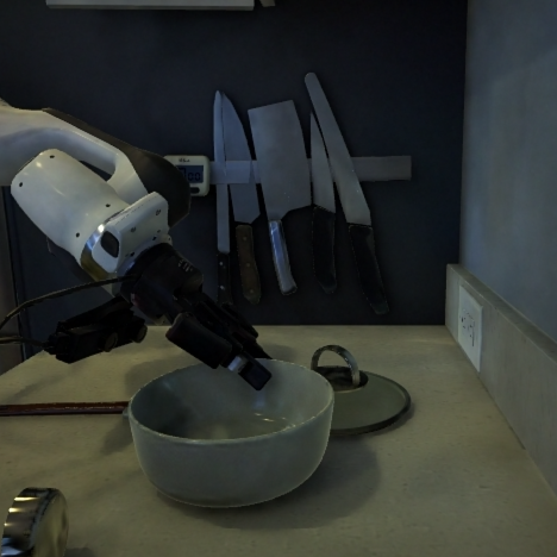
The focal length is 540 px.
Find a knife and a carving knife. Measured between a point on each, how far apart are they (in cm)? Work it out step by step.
Knife: at (331, 133), depth ≈ 83.8 cm
Carving knife: at (323, 168), depth ≈ 85.1 cm
Offset in the image plane ≈ 5.2 cm
Depth offset = 85.1 - 83.8 = 1.3 cm
Total distance = √(offset in the image plane² + depth offset²) = √(5.2² + 1.3²) = 5.4 cm
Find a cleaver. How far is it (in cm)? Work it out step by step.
Pixel: (281, 180)
Edge pixels: (264, 201), (310, 193)
Apparent size = √((310 - 264)² + (201 - 193)²) = 47 px
Actual size ≈ 7.5 cm
Depth = focal length · actual size / apparent size = 540 · 7.5 / 47 = 86.2 cm
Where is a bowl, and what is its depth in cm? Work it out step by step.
Pixel: (269, 443)
Edge pixels: (133, 442), (330, 425)
Apparent size = √((330 - 133)² + (442 - 425)²) = 198 px
Actual size ≈ 15.7 cm
Depth = focal length · actual size / apparent size = 540 · 15.7 / 198 = 42.8 cm
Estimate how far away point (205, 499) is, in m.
0.41
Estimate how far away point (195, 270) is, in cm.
56.2
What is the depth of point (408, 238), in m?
0.87
